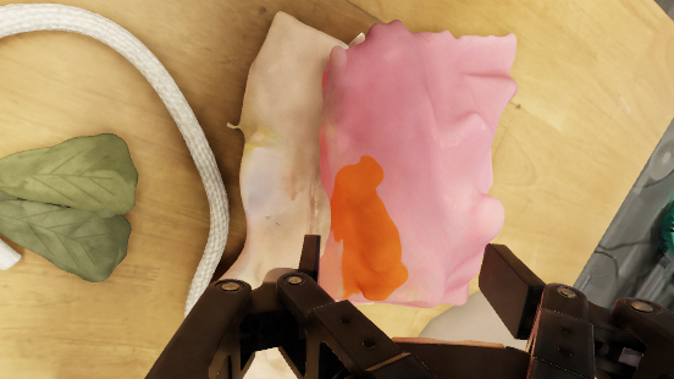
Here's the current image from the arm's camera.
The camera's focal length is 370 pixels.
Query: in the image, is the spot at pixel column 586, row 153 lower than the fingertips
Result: No
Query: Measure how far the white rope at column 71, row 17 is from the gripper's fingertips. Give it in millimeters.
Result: 219
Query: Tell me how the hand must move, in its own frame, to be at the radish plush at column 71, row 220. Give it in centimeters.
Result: left by 20.5, down by 1.7 and forward by 7.5
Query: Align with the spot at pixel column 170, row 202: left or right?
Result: left
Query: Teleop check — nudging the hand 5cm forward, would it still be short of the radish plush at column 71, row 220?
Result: Yes
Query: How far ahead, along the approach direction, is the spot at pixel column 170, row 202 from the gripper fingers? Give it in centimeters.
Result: 10.6
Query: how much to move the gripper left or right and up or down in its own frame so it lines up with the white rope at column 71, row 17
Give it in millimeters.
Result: left by 176 and up by 102
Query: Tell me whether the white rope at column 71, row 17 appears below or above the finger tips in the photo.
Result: Above
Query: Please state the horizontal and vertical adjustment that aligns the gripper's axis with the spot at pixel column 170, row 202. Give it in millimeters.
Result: left by 150 and down by 13
